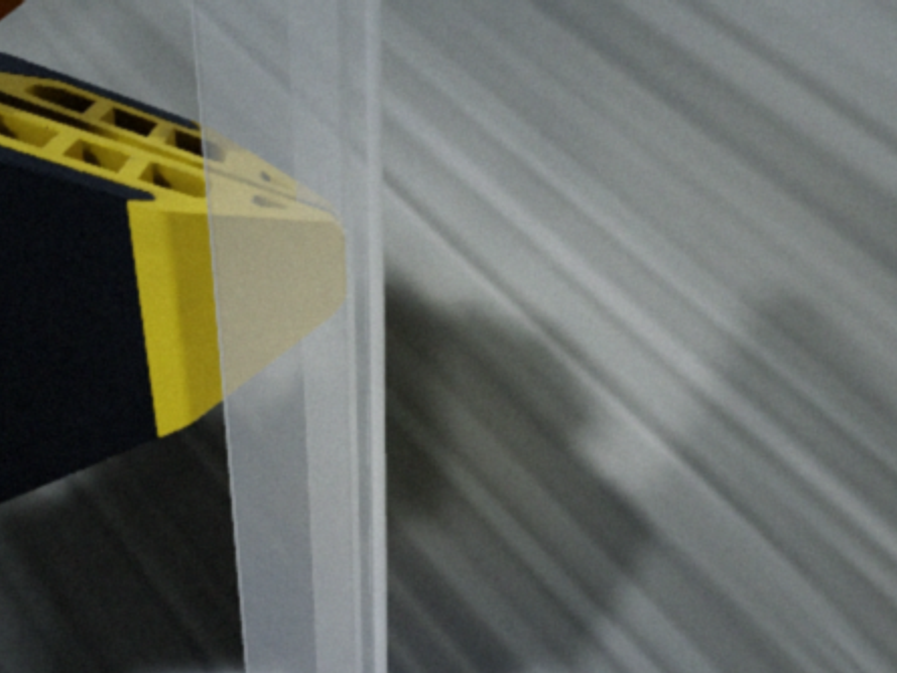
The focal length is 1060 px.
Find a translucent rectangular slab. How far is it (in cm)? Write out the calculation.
Pixel: (325, 327)
Opposite edges: (223, 403), (384, 402)
Size in pixels = sqrt((384 - 223)^2 + (403 - 402)^2) = 161 px
True size ≈ 1.1 cm
Distance from the camera = focal length * true size / size in pixels = 1060 * 1.1 / 161 = 7.2 cm
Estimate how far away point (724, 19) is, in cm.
36.3
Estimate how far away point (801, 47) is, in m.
0.353
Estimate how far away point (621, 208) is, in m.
0.343
